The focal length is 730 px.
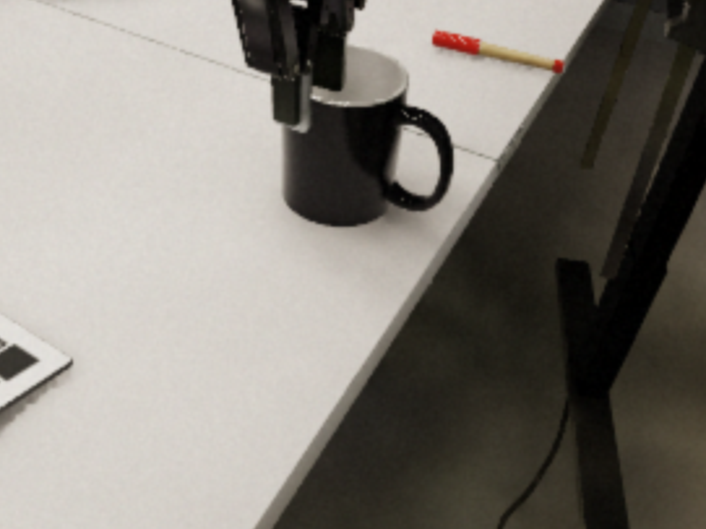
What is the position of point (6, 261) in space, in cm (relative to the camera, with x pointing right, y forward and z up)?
(-20.7, 46.4, 0.2)

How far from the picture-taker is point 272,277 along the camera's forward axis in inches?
18.40

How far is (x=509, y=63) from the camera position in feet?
2.316

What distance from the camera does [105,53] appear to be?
65.9 cm

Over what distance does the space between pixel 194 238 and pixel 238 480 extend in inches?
7.18

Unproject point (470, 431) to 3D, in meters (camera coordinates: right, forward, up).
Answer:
(0.208, 1.266, -0.290)

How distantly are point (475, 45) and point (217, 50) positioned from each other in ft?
0.798

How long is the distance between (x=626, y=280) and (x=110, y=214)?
779mm

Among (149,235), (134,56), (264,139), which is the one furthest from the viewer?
(134,56)

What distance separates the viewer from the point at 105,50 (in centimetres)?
66.2

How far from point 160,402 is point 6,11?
0.484m

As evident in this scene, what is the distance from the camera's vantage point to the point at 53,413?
38.7cm

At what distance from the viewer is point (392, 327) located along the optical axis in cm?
45.3

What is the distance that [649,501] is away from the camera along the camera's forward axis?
1.181 meters

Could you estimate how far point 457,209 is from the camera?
0.530 meters

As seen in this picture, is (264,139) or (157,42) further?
(157,42)
